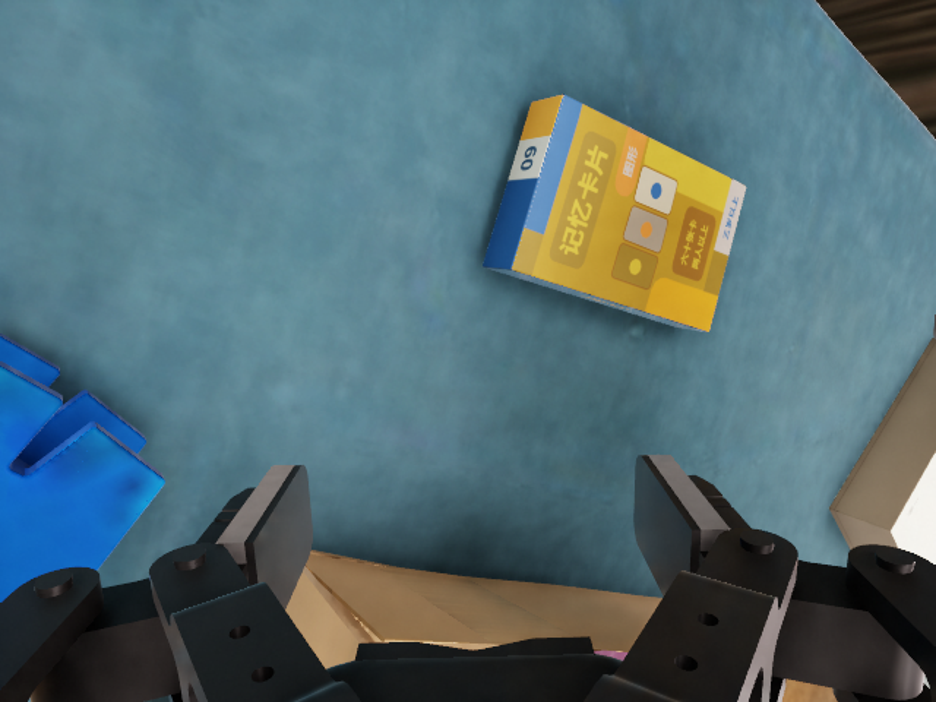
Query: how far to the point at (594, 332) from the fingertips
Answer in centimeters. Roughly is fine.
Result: 23 centimeters
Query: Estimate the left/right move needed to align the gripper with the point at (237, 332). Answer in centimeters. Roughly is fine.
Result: left by 9 centimeters
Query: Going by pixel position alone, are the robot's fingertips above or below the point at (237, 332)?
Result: below
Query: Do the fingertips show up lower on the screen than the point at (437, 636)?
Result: no
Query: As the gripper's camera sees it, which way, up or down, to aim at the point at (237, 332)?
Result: up
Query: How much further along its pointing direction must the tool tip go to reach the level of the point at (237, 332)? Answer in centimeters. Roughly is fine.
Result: 12 centimeters
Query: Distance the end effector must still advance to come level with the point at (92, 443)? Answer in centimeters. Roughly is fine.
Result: 4 centimeters
